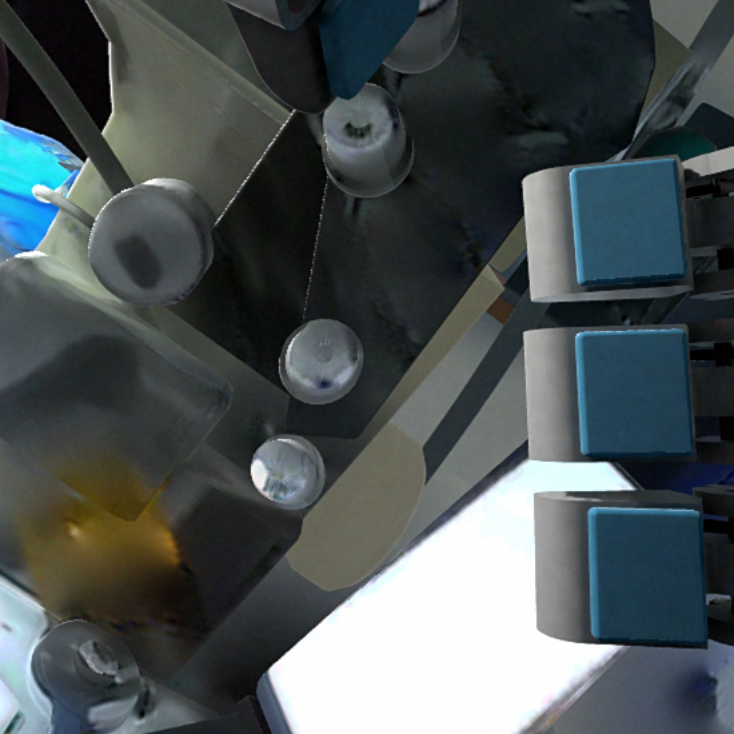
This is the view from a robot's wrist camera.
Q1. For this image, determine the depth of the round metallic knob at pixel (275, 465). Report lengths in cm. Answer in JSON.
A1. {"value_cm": 22.7}

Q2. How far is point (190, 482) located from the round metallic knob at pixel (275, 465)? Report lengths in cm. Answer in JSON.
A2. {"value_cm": 4.9}

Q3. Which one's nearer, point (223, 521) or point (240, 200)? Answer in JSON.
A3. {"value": "point (240, 200)"}

